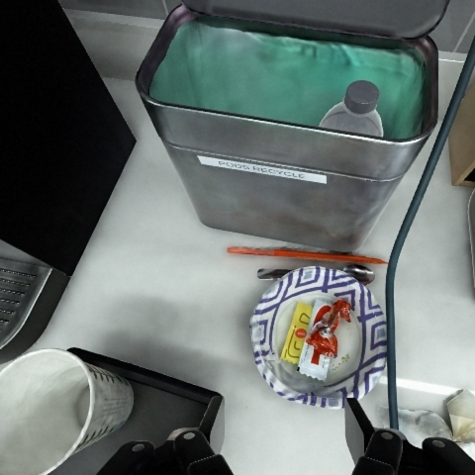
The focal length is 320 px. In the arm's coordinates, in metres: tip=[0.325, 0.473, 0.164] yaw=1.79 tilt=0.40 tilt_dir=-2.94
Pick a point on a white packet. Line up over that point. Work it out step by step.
White packet: pixel (311, 357)
Where the gripper would land: (279, 394)
Offset right in the picture ≈ 0.036 m
Offset up in the picture ≈ 0.038 m
Picture right, in the arm's axes = (cos(yaw), sin(yaw)) = (cos(1.79), sin(1.79)) = (-0.217, 0.976)
Picture up, in the arm's axes = (-sin(yaw), cos(yaw)) = (-0.976, -0.217)
Move = offset right * picture right + offset up * picture up = 0.036 * (-0.217, 0.976) + 0.038 * (-0.976, -0.217) = (-0.045, 0.027) m
Target = tip + move = (0.325, 0.473) + (-0.045, 0.027) = (0.280, 0.500) m
Distance to move = sqrt((-0.045)^2 + 0.027^2) = 0.052 m
Lined up already (within 0.02 m)? 0.052 >= 0.02, so no
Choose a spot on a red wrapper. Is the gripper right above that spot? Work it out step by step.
Red wrapper: pixel (329, 320)
Where the gripper would land: (279, 394)
Offset right in the picture ≈ 0.057 m
Offset up in the picture ≈ 0.078 m
Picture right, in the arm's axes = (cos(yaw), sin(yaw)) = (cos(1.79), sin(1.79)) = (-0.217, 0.976)
Picture up, in the arm's axes = (-sin(yaw), cos(yaw)) = (-0.976, -0.217)
Move = offset right * picture right + offset up * picture up = 0.057 * (-0.217, 0.976) + 0.078 * (-0.976, -0.217) = (-0.088, 0.039) m
Target = tip + move = (0.325, 0.473) + (-0.088, 0.039) = (0.237, 0.512) m
Distance to move = sqrt((-0.088)^2 + 0.039^2) = 0.096 m
Lined up (within 0.02 m)? 0.096 >= 0.02, so no
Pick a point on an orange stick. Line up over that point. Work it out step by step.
Orange stick: pixel (309, 256)
Where the gripper would land: (279, 394)
Offset right in the picture ≈ 0.038 m
Offset up in the picture ≈ 0.160 m
Picture right, in the arm's axes = (cos(yaw), sin(yaw)) = (cos(1.79), sin(1.79)) = (-0.217, 0.976)
Picture up, in the arm's axes = (-sin(yaw), cos(yaw)) = (-0.976, -0.217)
Move = offset right * picture right + offset up * picture up = 0.038 * (-0.217, 0.976) + 0.160 * (-0.976, -0.217) = (-0.164, 0.002) m
Target = tip + move = (0.325, 0.473) + (-0.164, 0.002) = (0.161, 0.475) m
Distance to move = sqrt((-0.164)^2 + 0.002^2) = 0.164 m
Lined up already (within 0.02 m)? 0.164 >= 0.02, so no
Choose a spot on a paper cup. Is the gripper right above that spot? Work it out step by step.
Paper cup: pixel (71, 392)
Where the gripper would land: (279, 394)
Offset right in the picture ≈ -0.216 m
Offset up in the picture ≈ 0.002 m
Picture right, in the arm's axes = (cos(yaw), sin(yaw)) = (cos(1.79), sin(1.79)) = (-0.217, 0.976)
Picture up, in the arm's axes = (-sin(yaw), cos(yaw)) = (-0.976, -0.217)
Move = offset right * picture right + offset up * picture up = -0.216 * (-0.217, 0.976) + 0.002 * (-0.976, -0.217) = (0.045, -0.211) m
Target = tip + move = (0.325, 0.473) + (0.045, -0.211) = (0.370, 0.262) m
Distance to move = sqrt(0.045^2 + (-0.211)^2) = 0.216 m
Lined up (within 0.02 m)? 0.216 >= 0.02, so no
